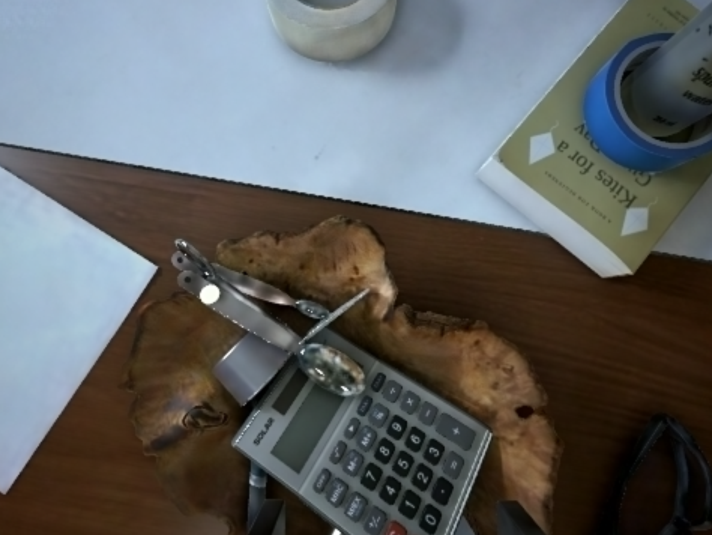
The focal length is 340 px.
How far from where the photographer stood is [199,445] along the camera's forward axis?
22.9cm

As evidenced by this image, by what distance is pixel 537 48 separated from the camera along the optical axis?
308 millimetres

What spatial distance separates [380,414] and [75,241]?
0.30 meters

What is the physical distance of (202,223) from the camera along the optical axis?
0.29 metres

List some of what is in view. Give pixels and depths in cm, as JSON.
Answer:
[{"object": "metal measuring spoons", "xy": [331, 377], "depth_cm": 22.4}, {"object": "small measuring cup", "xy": [251, 355], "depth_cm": 21.7}, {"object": "sunglasses", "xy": [699, 487], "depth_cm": 24.6}, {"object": "olive-green book", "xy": [547, 169], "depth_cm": 25.8}, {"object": "whitish tape roll", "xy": [326, 42], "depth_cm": 28.5}]

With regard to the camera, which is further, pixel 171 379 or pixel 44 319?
pixel 44 319

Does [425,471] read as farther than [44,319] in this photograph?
No

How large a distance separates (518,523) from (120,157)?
37.1 centimetres

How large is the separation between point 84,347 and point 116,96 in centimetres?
22.4

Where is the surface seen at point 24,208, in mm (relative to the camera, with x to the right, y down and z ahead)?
(-292, -52, 297)

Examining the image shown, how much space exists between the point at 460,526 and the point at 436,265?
0.626 feet

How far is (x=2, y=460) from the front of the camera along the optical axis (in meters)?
0.27

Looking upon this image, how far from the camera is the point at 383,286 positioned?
238 millimetres

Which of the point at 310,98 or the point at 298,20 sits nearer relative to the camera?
the point at 298,20

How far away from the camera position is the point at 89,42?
31.3 cm

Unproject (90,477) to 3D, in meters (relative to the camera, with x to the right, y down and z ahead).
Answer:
(-0.215, 0.170, 0.271)

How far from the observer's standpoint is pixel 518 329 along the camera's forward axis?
0.28 metres

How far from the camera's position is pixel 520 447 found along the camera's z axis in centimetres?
22.2
